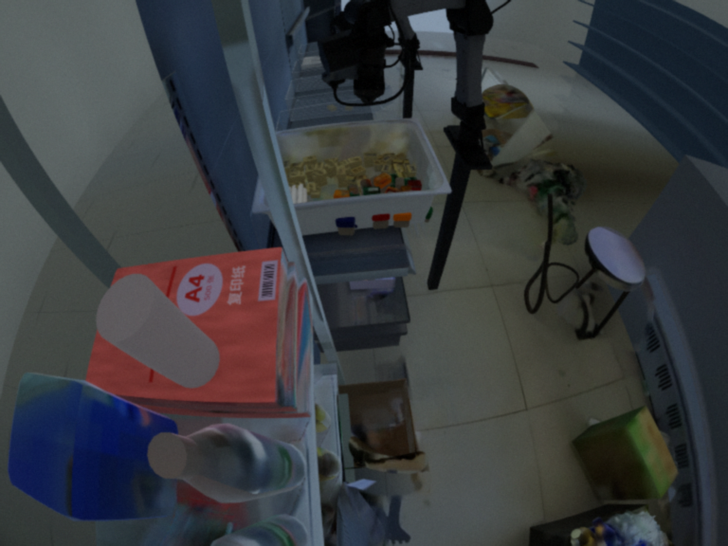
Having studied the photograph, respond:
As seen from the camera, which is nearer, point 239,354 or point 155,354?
point 155,354

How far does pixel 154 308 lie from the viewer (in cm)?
21.7

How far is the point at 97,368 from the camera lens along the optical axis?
316mm

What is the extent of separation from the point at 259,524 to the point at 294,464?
80 mm

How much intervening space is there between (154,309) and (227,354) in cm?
13.2

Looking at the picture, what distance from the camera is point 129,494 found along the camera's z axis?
0.221 m

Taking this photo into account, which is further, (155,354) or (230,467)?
(155,354)

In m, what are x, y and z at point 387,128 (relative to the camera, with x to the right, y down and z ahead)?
(0.056, -0.346, 0.702)

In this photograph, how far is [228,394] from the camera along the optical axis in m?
0.306

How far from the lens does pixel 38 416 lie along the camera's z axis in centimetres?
17.8

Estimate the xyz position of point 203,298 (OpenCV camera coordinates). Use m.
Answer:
(-0.211, 0.033, 0.377)

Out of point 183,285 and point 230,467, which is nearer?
point 230,467

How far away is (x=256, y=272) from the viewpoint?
1.302ft

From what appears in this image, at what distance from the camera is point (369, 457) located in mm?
851

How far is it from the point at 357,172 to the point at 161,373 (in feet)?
1.952

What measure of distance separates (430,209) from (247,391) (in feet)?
1.594

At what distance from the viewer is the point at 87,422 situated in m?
0.200
